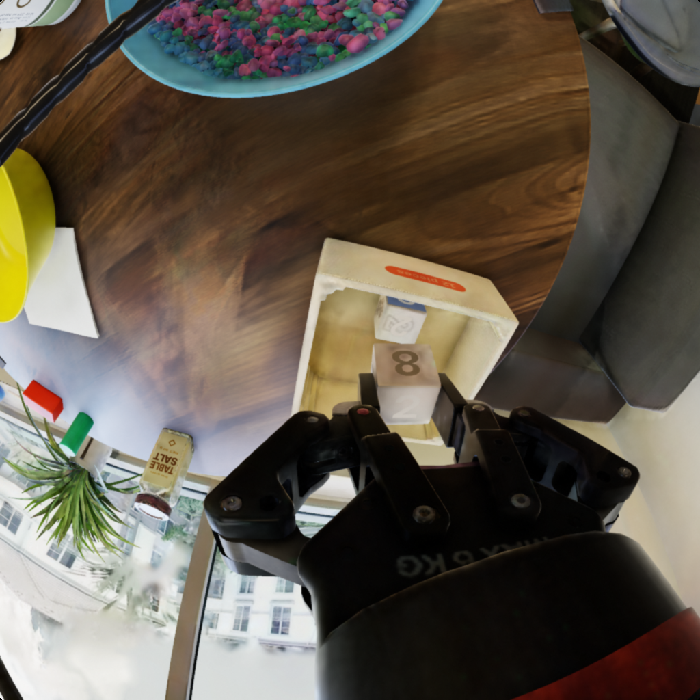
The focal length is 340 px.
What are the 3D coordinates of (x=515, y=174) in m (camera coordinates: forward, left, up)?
(0.194, -0.114, 0.121)

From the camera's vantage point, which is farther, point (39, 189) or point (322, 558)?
point (39, 189)

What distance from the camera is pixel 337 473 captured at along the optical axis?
81.6 centimetres

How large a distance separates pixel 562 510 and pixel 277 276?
9.16 inches

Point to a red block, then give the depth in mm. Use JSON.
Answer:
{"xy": [37, 392], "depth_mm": 333}

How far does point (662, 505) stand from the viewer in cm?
85.0

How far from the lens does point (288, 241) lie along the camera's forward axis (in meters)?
0.233

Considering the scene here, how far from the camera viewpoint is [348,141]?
7.43 inches

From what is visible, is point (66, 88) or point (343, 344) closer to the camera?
point (66, 88)

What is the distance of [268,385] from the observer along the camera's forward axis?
0.322m

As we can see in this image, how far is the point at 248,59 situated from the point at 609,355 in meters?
1.190

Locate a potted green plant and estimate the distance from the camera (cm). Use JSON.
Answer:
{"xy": [80, 472], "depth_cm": 62.3}

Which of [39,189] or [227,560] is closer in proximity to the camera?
[227,560]

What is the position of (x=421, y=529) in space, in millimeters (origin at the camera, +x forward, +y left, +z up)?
(66, -16, -39)

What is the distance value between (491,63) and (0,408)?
1.402 meters

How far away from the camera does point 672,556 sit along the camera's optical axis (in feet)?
2.309

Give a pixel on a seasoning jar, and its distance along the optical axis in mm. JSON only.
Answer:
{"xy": [166, 470], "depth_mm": 330}

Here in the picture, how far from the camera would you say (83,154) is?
0.178 m

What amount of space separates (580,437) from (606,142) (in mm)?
1011

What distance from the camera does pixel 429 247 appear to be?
233 mm
